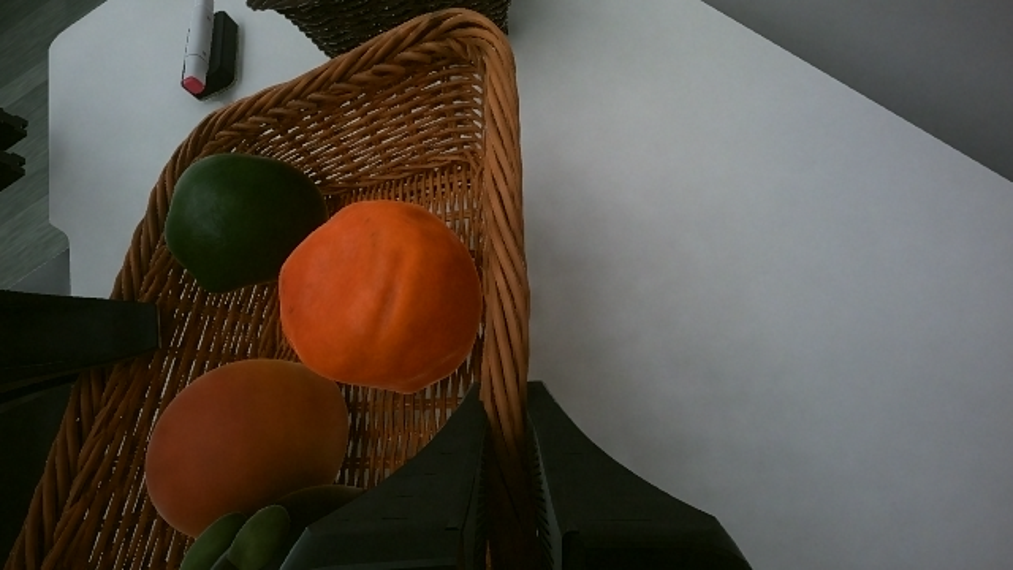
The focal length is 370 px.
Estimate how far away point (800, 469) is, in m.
0.168
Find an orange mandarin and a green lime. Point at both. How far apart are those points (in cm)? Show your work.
Orange mandarin: pixel (405, 271), depth ≈ 11.2 cm
Green lime: pixel (225, 211), depth ≈ 16.0 cm
Difference in the image plane ≈ 9.6 cm
Depth difference = 16.0 − 11.2 = 4.8 cm
Total distance = √(difference in the image plane² + depth difference²) = √(9.6² + 4.8²) = 10.7 cm
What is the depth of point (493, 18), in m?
0.276
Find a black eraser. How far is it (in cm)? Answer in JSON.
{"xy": [227, 56], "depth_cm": 38.4}
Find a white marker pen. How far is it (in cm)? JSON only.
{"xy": [201, 40], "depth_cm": 37.5}
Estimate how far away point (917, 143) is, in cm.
20.5
